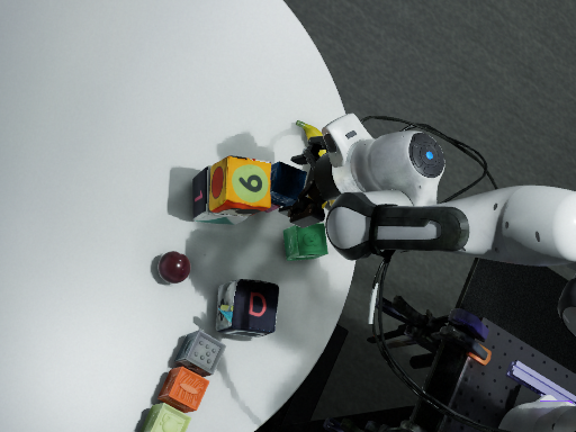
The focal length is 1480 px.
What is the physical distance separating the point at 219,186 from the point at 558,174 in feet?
5.217

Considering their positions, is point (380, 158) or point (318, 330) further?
point (318, 330)

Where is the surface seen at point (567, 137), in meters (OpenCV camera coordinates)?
(0.713, -0.199, 3.786)

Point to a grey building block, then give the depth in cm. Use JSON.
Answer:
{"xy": [195, 358], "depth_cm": 238.3}

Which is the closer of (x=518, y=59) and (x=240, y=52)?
(x=240, y=52)

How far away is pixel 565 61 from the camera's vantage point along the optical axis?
12.574 feet

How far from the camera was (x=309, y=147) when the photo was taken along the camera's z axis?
2.438 meters

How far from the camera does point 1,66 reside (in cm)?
239.1

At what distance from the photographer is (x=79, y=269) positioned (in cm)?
238.1

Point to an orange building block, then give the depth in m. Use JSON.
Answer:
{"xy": [183, 381], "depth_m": 2.366}

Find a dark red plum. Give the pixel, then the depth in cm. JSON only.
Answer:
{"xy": [173, 270], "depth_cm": 240.4}

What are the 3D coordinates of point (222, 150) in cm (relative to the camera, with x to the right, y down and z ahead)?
(-11.2, -11.2, 253.1)

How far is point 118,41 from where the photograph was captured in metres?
2.487

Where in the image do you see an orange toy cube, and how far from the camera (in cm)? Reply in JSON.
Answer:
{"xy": [237, 197], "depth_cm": 235.0}

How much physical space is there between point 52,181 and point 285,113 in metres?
0.446

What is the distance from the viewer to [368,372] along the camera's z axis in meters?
3.406

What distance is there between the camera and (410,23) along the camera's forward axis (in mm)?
3648

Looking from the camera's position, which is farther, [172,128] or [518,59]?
[518,59]

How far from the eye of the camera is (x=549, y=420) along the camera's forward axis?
7.715ft

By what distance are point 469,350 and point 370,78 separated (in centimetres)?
123.3

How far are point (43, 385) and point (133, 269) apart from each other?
24.2cm
